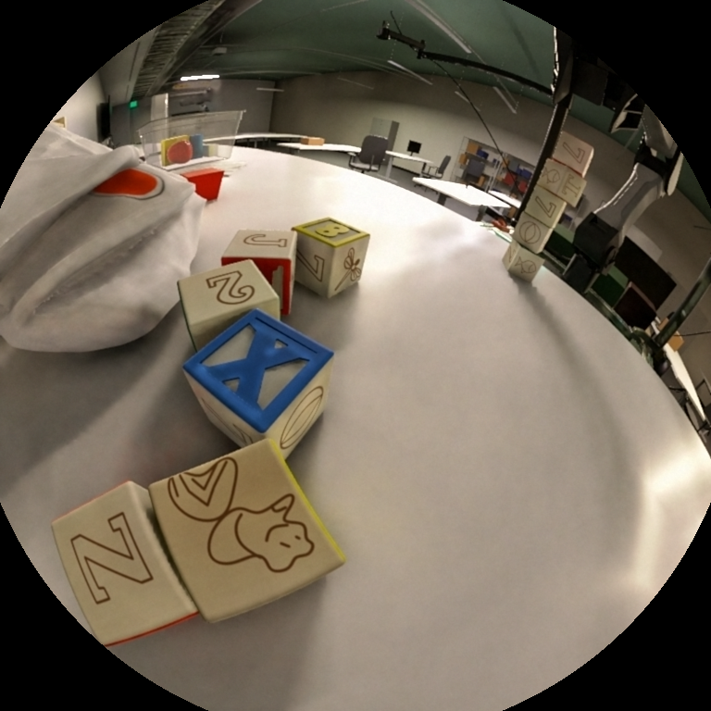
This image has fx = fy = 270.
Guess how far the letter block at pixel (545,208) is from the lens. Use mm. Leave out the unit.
165
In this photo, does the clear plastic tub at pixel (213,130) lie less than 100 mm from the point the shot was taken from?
no
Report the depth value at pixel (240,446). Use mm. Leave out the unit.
77
